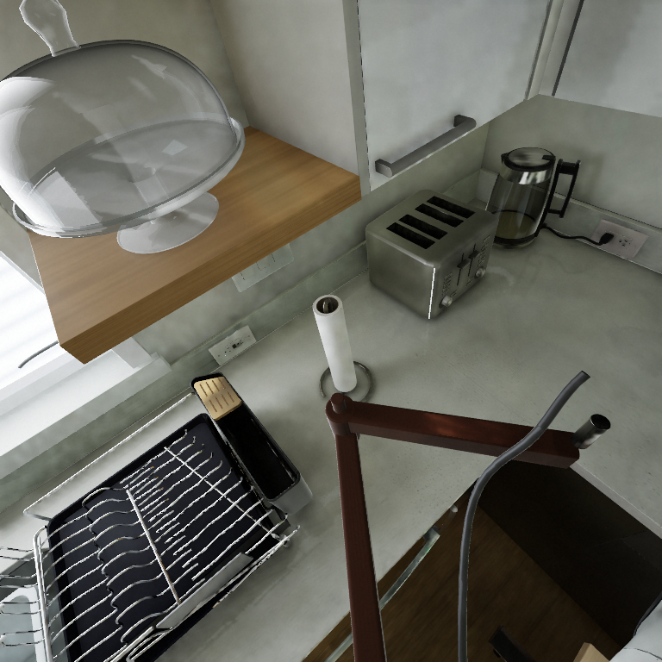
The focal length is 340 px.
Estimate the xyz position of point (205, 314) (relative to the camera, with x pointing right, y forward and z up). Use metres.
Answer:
(-0.313, 0.861, 0.042)

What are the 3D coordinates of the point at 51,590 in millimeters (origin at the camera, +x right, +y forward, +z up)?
(-695, 856, -645)

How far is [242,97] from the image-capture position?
62.4 cm

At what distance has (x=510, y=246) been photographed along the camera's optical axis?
1091mm

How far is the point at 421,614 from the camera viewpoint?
1282mm

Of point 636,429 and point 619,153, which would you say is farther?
point 619,153

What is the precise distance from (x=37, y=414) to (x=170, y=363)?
289 mm

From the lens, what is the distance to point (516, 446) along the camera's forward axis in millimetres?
186

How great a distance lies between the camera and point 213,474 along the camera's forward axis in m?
0.735

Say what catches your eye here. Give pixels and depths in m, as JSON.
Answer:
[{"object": "steel toaster", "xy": [421, 228], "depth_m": 0.945}, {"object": "glass cake stand", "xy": [137, 235], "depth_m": 0.464}, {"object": "electric kettle", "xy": [527, 165], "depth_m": 0.925}, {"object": "cutlery caddy", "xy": [222, 397], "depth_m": 0.697}, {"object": "dish rack", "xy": [132, 535], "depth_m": 0.683}]

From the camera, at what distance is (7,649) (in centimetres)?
75.4

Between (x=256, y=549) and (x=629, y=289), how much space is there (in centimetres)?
112.4

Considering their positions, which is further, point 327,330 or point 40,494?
point 40,494

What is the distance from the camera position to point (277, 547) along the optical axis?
0.594 meters

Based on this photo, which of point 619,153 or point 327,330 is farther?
point 619,153

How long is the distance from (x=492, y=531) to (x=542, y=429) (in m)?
1.551

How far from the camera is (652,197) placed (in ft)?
2.915

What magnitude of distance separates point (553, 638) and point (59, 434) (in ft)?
5.466
